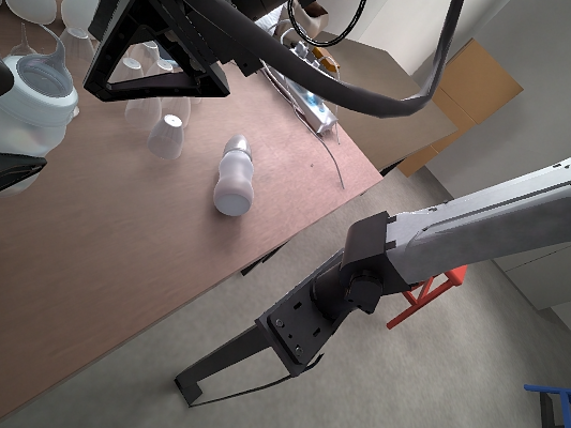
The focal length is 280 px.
please estimate depth for the bottle at (235, 193)
A: 361 millimetres
B: 87 millimetres
C: 177 millimetres
D: 43 millimetres
Answer:
A
How far away from the viewer does the translucent cap at (161, 142) sit?
A: 378 millimetres
B: 188 millimetres
C: 267 millimetres
Answer:
A
Find the distance between the spot at (446, 48) and the camera.
A: 24 millimetres
B: 111 millimetres
C: 52 millimetres
Answer:
B
How long would a straight line from the bottle at (235, 193) to the translucent cap at (161, 142) be?
A: 234 millimetres
B: 61 millimetres
C: 120 millimetres
D: 31 millimetres
Answer:
C
How far from the camera would you say the spot at (326, 138) is?
A: 245 millimetres
B: 148 millimetres
C: 673 millimetres
D: 406 millimetres
Answer:
C
The spot at (437, 217) and the teat at (59, 83): which one is nearer to the camera?
A: the spot at (437, 217)
B: the teat at (59, 83)
Answer:
B
Depth of the spot at (424, 318) from the viewer?
A: 1143 millimetres
B: 780 millimetres
C: 1675 millimetres
Answer:
C
What's the distance to the spot at (369, 171) from the camera position?
A: 696 millimetres
B: 371 millimetres
Answer:
A
